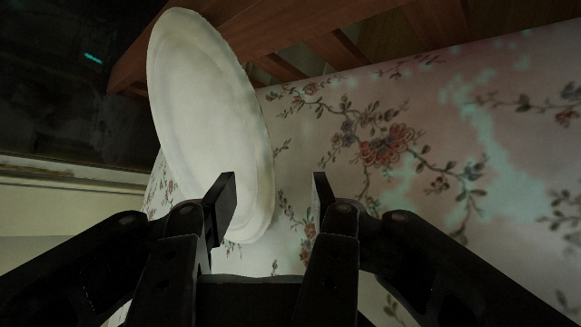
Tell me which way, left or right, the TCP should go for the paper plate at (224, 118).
Left
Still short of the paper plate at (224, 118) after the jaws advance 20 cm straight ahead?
No
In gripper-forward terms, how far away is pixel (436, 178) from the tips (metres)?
0.023 m
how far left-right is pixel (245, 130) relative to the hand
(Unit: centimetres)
Left by 3.0 cm
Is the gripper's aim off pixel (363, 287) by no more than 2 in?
No
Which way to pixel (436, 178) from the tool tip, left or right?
Right
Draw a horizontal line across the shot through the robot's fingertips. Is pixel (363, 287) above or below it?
Below
